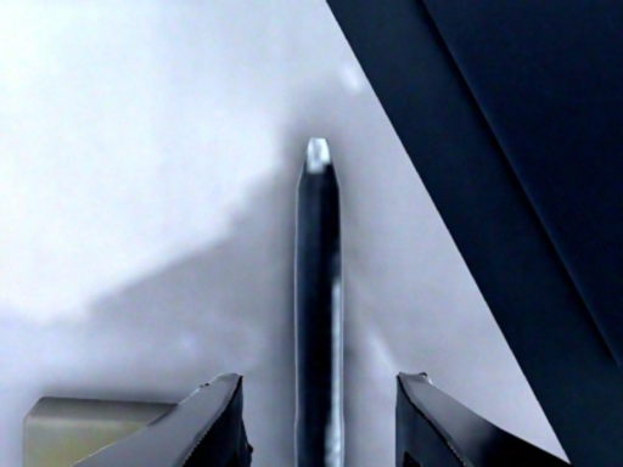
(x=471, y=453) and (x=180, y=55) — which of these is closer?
(x=471, y=453)

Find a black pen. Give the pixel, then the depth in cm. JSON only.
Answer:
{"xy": [318, 428], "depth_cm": 12.4}

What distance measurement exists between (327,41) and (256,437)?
8.2 cm

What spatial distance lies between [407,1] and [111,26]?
0.05 metres

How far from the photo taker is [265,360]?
130mm

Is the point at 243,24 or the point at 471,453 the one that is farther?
the point at 243,24

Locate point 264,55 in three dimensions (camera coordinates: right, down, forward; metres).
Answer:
(-0.008, -0.032, 0.114)

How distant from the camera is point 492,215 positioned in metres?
0.12

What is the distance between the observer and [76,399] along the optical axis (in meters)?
0.13

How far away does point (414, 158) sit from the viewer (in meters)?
0.12

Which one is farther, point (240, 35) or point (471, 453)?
point (240, 35)

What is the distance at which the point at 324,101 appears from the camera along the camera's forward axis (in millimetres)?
116

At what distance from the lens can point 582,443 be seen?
5.33 inches

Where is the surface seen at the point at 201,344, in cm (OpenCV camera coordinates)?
(-2.2, 2.3, 12.9)

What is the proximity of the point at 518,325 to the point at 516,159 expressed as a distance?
0.03m

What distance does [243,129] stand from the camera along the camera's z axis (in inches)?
4.62

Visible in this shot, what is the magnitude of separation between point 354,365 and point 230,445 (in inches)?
1.76

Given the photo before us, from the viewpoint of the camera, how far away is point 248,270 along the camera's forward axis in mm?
125
